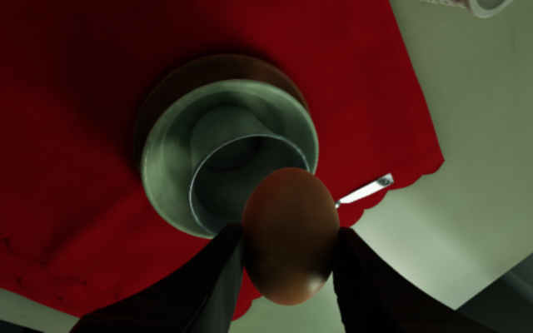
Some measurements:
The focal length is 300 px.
Question: Okay, and how long is the brown egg?
Answer: I make the brown egg about 5.3 centimeters.

Question: Edge to edge, how wide is the brown egg?
Answer: Best guess: 3.5 centimeters.

Question: Is it the brown egg or the table knife that's farther from the camera?
Answer: the table knife

